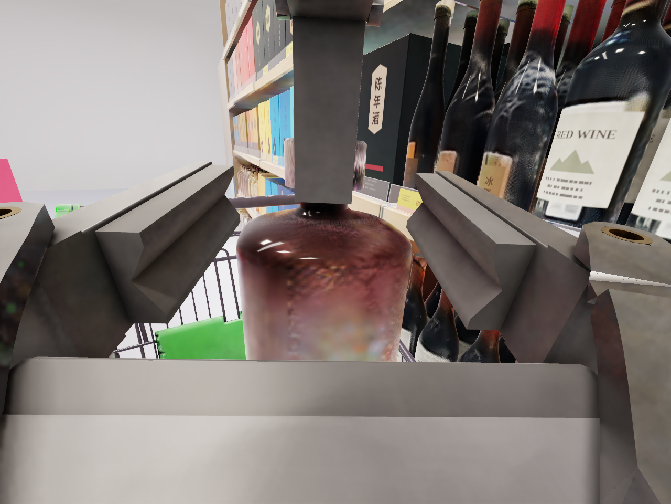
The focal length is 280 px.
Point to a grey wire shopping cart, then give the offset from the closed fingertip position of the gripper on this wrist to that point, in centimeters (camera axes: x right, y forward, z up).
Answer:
(210, 333), offset (-23.9, 44.0, -18.1)

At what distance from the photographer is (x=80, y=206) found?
1.695 feet

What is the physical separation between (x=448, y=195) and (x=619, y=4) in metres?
0.544

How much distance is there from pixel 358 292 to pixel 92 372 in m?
0.099

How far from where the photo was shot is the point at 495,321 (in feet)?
0.200

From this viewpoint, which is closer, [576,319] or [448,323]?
[576,319]

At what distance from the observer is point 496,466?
19mm

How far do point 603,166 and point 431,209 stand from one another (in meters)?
0.295

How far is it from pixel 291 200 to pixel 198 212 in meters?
0.644

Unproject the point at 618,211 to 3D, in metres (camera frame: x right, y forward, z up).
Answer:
(0.289, 0.288, 0.041)

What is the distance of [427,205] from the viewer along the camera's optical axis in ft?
0.321

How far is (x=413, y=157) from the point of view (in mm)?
494

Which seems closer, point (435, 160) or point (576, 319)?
point (576, 319)

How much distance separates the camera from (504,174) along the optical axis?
36.0cm

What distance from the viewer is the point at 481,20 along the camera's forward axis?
0.378 m

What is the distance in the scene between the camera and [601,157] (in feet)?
0.886

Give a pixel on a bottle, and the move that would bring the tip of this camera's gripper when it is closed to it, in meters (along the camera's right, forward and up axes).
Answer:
(523, 128), offset (0.228, 0.227, 0.124)

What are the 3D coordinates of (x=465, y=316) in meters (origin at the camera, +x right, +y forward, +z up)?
(0.029, 0.062, -0.014)

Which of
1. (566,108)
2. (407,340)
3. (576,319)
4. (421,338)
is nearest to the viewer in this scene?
(576,319)
